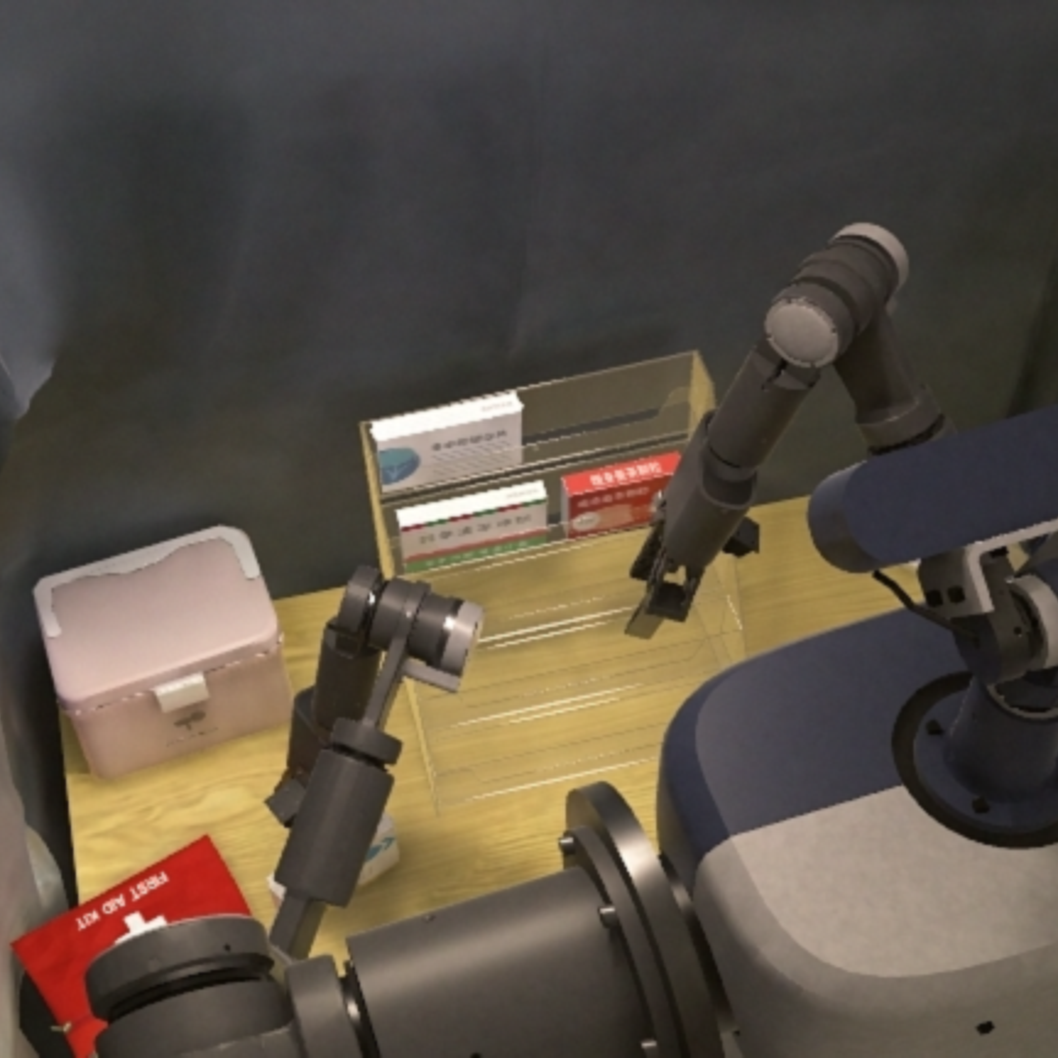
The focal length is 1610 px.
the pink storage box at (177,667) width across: 0.22 metres
